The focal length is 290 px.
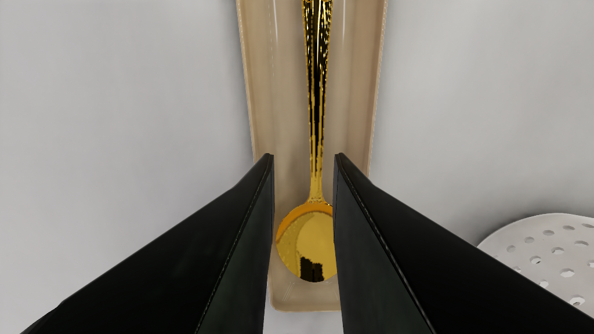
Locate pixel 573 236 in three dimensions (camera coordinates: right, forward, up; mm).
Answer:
(127, 132, -32)

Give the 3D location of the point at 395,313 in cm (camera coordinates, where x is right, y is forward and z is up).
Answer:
(1.4, 4.0, -2.1)

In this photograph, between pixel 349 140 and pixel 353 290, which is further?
pixel 349 140

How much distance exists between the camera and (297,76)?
0.398 feet

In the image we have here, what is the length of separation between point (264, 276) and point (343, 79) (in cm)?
8.5

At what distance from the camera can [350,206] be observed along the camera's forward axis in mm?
67

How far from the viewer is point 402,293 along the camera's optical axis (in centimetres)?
3.8

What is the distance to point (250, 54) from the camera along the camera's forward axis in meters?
0.109

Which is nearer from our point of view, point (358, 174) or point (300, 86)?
point (358, 174)

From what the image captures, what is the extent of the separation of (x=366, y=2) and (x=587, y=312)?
13.8 cm

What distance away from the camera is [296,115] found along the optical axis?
5.09 inches

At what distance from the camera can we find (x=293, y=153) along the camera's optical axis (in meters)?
0.138

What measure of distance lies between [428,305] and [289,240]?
0.424 ft

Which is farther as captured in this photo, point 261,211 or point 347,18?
point 347,18

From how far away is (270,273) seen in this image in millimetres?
161

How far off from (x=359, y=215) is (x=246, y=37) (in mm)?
80

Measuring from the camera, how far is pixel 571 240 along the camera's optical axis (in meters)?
0.130

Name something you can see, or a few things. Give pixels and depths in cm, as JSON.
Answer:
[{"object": "gold utensil", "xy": [305, 230], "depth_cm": 16.0}]
